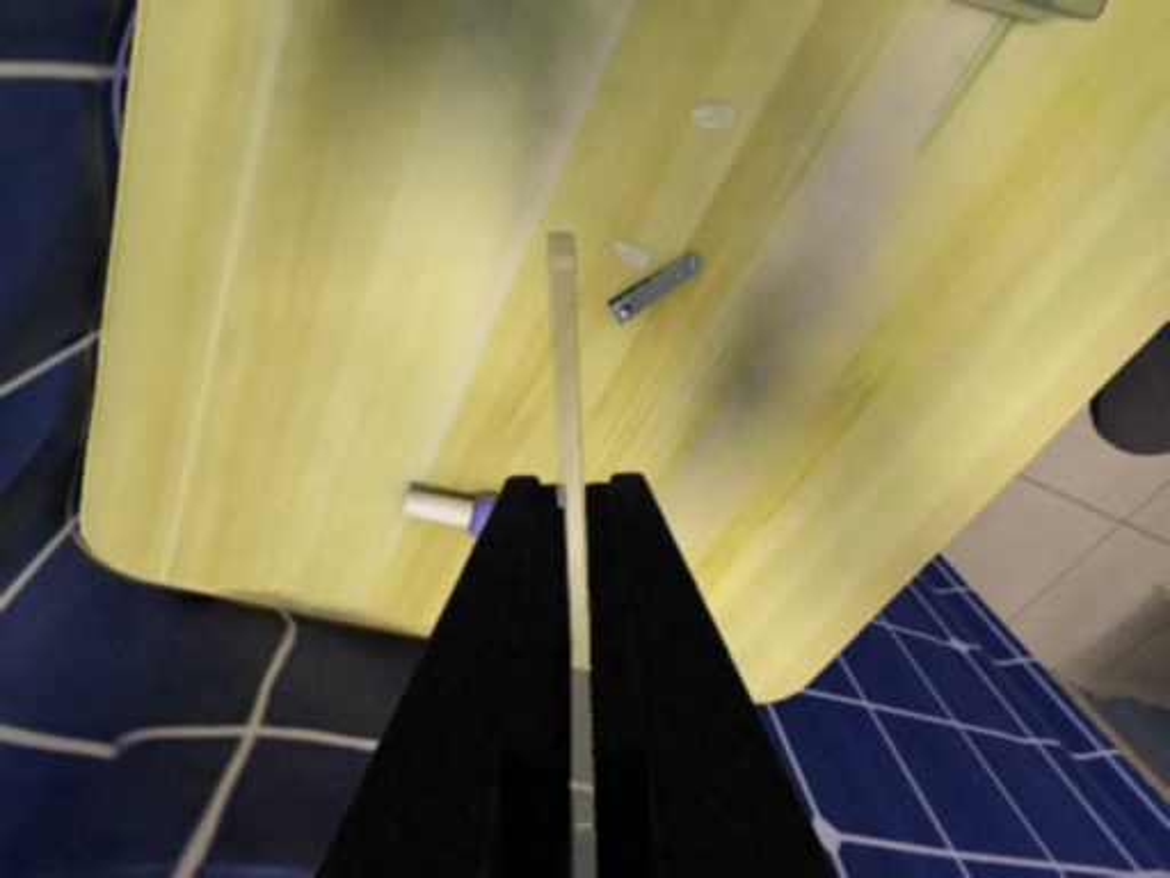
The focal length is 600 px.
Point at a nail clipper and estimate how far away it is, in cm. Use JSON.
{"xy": [636, 298], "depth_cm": 33.3}
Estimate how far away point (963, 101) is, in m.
0.310
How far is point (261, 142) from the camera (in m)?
0.278
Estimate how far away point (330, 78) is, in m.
0.269
